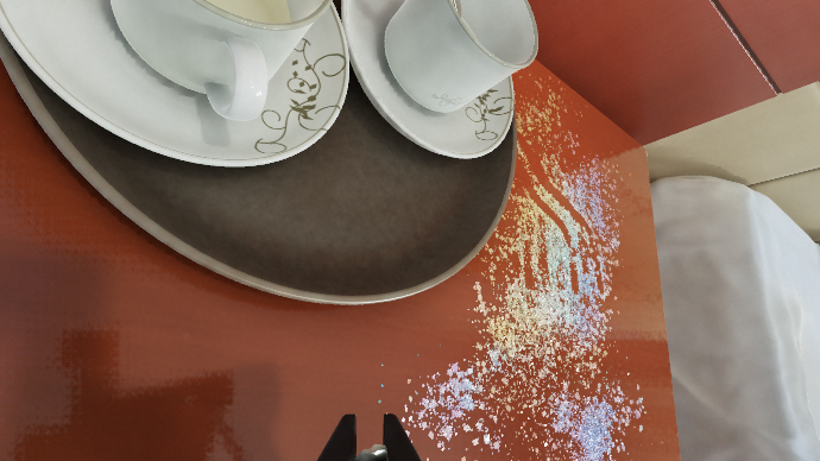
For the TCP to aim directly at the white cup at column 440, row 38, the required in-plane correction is 0.035 m to the right and 0.112 m up.
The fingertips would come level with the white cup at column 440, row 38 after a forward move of 0.136 m.
